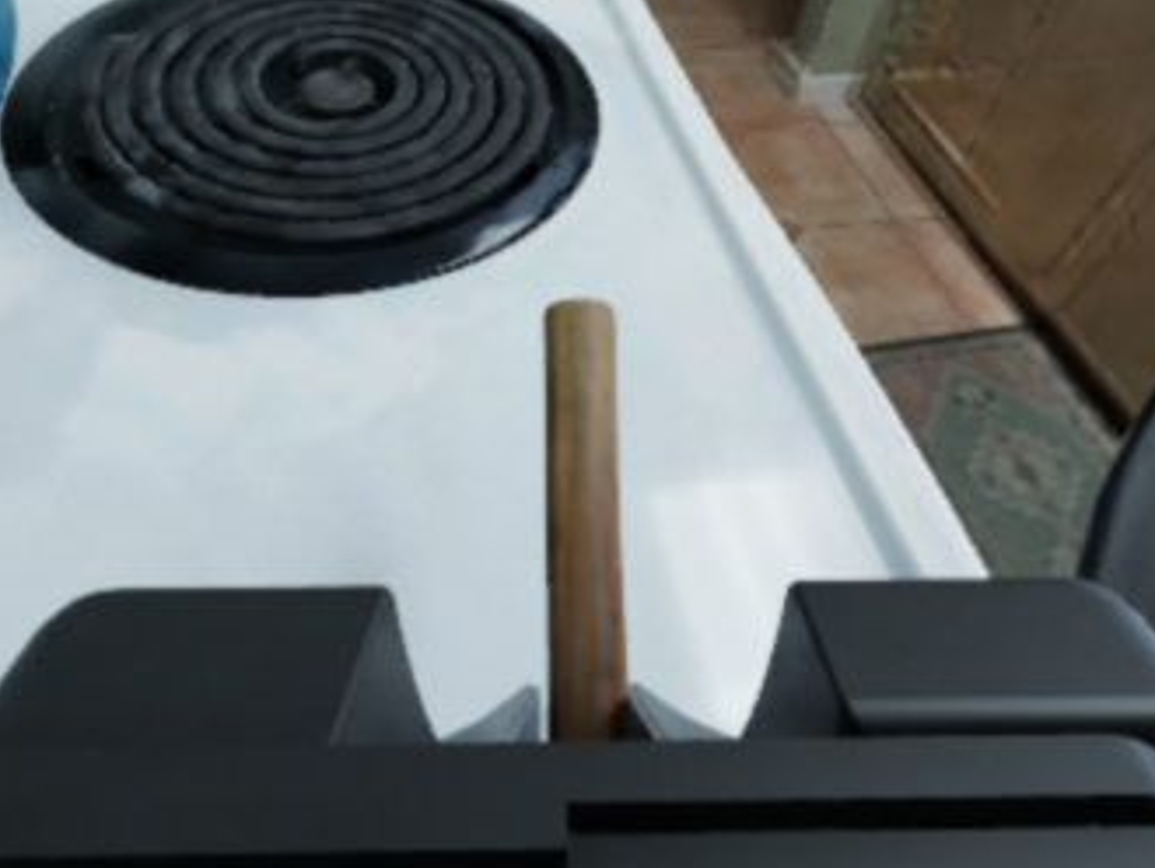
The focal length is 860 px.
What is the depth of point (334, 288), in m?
0.30
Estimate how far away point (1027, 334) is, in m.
1.64
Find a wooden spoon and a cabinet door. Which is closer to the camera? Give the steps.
Wooden spoon: pixel (572, 411), depth ≈ 16.0 cm
Cabinet door: pixel (1058, 120), depth ≈ 152.5 cm
Depths: 16.0 < 152.5
Closer to the camera: wooden spoon
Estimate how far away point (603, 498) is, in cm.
15.4
